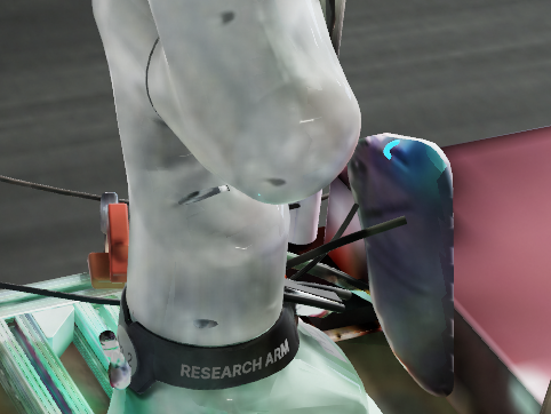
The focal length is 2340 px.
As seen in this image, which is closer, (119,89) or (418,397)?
(119,89)

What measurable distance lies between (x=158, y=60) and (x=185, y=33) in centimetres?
6.3

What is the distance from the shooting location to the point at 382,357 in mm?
1918

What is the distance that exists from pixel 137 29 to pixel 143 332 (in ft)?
0.718

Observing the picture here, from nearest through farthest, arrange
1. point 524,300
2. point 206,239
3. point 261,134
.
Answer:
1. point 261,134
2. point 206,239
3. point 524,300

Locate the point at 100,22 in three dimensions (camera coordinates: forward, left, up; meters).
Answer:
(1.586, 0.119, 0.125)

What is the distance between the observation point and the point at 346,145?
4.818ft

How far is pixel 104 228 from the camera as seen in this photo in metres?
1.959

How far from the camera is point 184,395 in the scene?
162.4cm

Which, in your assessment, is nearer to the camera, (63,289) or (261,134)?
(261,134)

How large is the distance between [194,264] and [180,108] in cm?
13.5

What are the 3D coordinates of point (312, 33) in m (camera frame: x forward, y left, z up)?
(1.461, -0.023, 0.108)

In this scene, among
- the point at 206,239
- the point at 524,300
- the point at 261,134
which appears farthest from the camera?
the point at 524,300

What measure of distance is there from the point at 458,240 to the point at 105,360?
0.307 metres

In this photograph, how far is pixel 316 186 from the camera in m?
1.474

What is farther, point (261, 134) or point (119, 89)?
point (119, 89)

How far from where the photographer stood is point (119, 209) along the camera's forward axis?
1.943 meters

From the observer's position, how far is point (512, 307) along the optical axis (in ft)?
6.027

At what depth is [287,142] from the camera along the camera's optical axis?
1440mm

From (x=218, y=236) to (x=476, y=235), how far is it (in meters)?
0.408

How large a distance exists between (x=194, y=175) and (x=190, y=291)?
0.078 meters

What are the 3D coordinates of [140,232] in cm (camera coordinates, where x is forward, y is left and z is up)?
(158.6, 9.2, -1.7)

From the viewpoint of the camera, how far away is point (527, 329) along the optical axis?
5.947 ft
